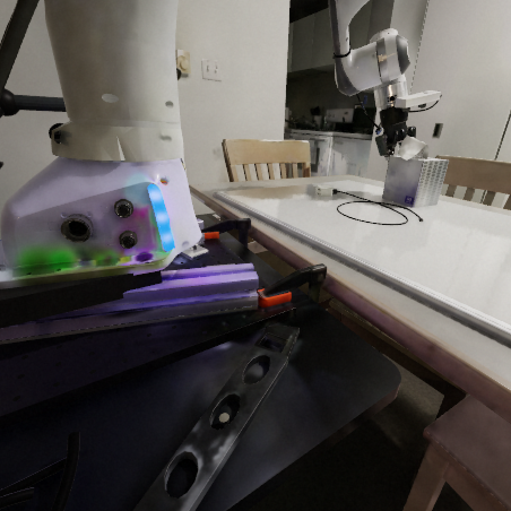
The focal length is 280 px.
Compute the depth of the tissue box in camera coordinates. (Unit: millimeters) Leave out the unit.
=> 778
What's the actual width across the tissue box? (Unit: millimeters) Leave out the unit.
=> 157
